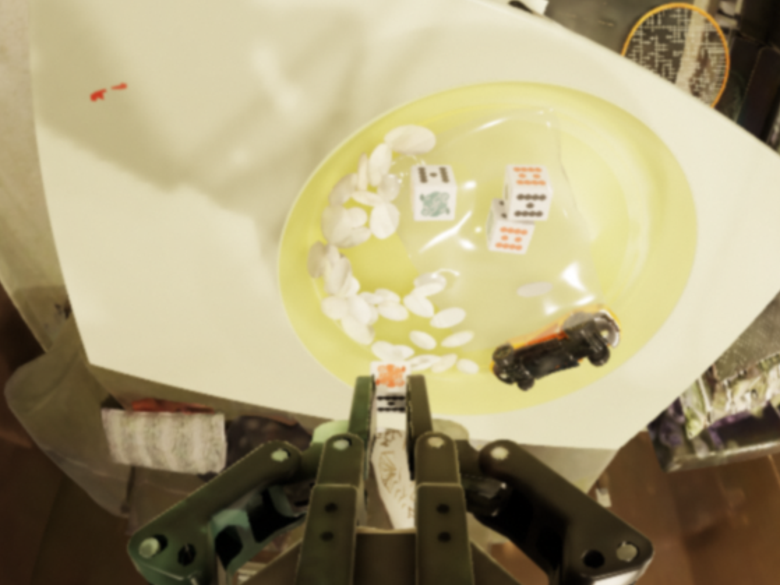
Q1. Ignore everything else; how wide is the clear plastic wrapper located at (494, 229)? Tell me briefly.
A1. Side to side, the width of the clear plastic wrapper located at (494, 229) is about 70mm.

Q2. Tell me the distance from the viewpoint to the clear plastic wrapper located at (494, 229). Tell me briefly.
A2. From the viewpoint of this photo, the clear plastic wrapper located at (494, 229) is 172mm away.

